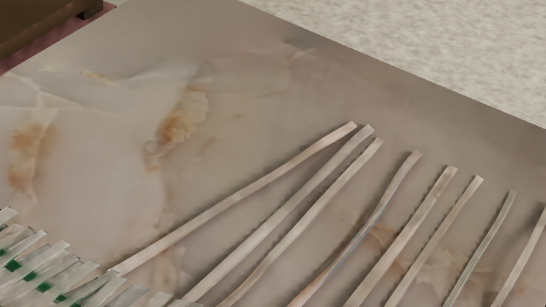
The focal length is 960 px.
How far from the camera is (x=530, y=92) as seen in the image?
2269 millimetres

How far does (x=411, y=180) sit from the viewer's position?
943mm

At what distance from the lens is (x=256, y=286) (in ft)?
2.679

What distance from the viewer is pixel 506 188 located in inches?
37.28

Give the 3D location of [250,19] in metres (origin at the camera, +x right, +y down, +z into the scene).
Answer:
(-0.027, -0.160, 1.142)

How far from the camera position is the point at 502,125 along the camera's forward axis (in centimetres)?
102.7

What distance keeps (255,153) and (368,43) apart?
1484mm

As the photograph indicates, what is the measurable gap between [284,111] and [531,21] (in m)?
1.702

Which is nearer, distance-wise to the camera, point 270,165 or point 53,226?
point 53,226

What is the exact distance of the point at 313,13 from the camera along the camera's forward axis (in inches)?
98.10

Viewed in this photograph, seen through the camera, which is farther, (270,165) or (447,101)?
(447,101)

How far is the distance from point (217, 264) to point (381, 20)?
5.734 ft

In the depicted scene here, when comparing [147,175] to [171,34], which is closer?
[147,175]

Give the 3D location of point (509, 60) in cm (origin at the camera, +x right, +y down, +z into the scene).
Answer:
(58.6, -23.1, 237.9)

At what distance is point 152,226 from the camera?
86.0cm

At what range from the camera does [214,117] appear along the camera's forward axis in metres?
0.991

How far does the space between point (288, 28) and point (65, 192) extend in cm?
37.5
